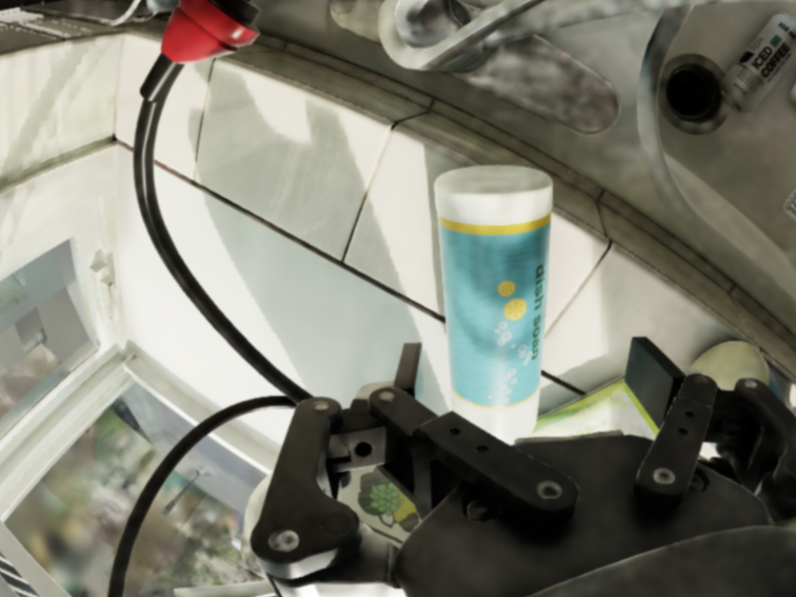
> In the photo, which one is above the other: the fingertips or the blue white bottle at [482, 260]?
The blue white bottle at [482, 260]
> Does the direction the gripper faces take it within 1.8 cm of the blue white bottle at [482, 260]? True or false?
False
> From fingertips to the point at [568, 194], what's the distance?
Approx. 15.5 cm
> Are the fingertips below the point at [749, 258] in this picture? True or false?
True
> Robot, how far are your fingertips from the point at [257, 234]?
Approx. 23.4 cm
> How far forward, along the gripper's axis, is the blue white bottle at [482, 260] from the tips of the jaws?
Approx. 3.6 cm
